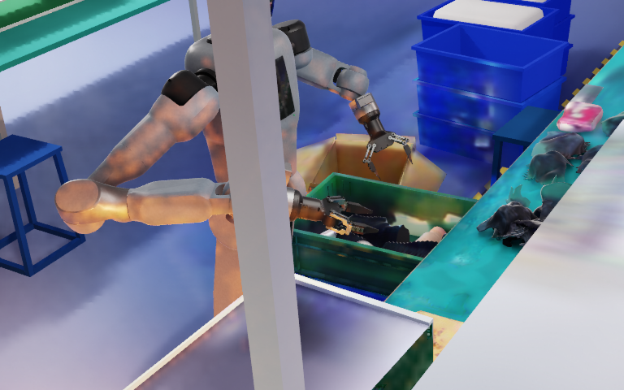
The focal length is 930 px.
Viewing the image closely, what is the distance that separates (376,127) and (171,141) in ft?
2.680

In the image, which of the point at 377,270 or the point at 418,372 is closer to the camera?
the point at 418,372

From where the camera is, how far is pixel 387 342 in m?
1.400

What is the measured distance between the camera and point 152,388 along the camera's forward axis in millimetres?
1341

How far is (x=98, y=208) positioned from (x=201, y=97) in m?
0.337

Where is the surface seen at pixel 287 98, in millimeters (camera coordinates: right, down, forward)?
(-60, -234, 2258)

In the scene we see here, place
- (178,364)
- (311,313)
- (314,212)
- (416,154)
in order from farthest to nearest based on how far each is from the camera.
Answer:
(416,154)
(314,212)
(311,313)
(178,364)

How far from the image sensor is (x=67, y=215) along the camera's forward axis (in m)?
1.970

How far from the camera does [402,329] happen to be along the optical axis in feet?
4.679

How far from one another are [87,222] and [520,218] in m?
1.060

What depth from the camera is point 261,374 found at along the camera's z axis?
0.914 meters

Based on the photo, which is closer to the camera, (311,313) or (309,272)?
(311,313)

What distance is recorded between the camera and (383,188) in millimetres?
3217

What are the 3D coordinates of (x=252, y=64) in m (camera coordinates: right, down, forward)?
(-0.049, -0.106, 0.755)

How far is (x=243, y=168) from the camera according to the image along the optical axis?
806mm

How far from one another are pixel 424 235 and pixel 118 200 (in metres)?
1.350

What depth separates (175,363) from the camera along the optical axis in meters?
1.389

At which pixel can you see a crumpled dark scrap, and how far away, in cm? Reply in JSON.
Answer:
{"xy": [503, 224], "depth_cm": 233.5}
